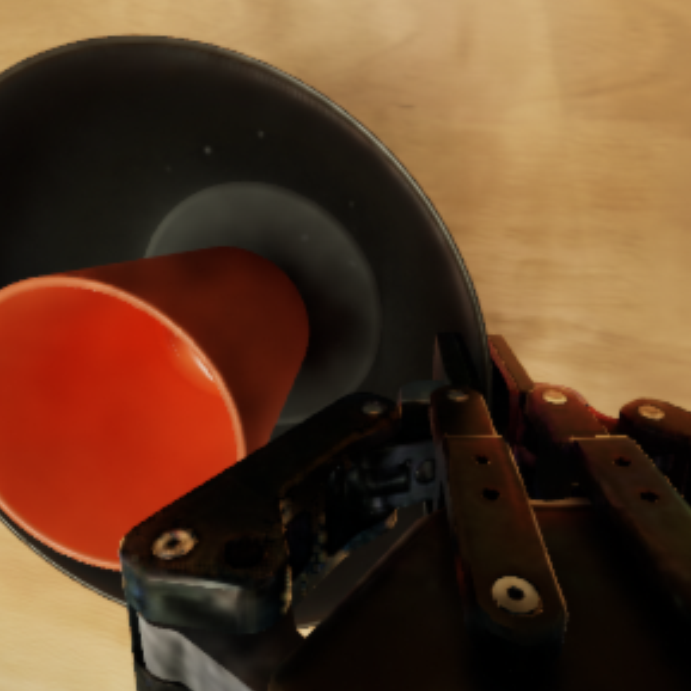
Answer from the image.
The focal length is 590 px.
I'm trying to figure out if pixel x=584, y=309 or the orange cup near x=84, y=374 is closer to the camera. Which? orange cup near x=84, y=374
In the actual world, pixel x=350, y=445 is how far from the orange cup near x=84, y=374 (centimetres)? 11.4
Is pixel x=414, y=125 set back farther from the camera than pixel x=350, y=445? yes
What's the depth to pixel x=297, y=400 (centimetres)? 22.8
